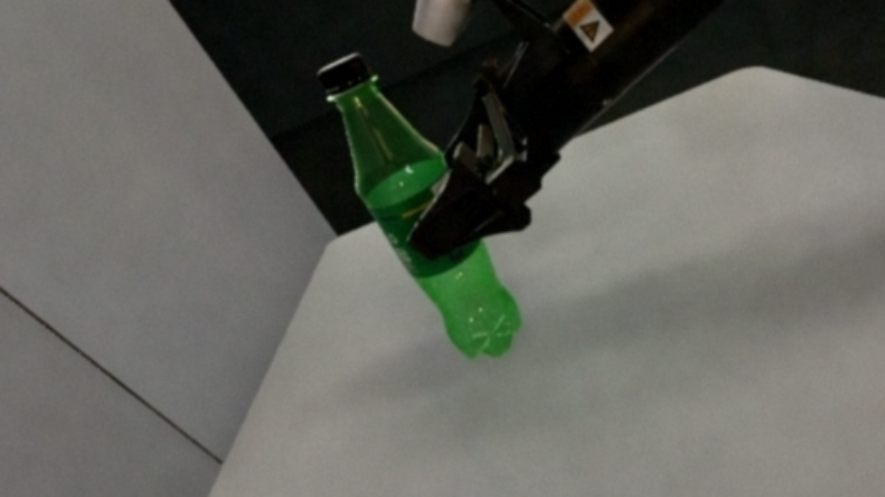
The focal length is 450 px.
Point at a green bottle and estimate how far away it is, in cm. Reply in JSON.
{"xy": [452, 284], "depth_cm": 31.5}
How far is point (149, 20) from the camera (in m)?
0.513
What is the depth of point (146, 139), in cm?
44.0
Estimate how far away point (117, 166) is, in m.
0.396
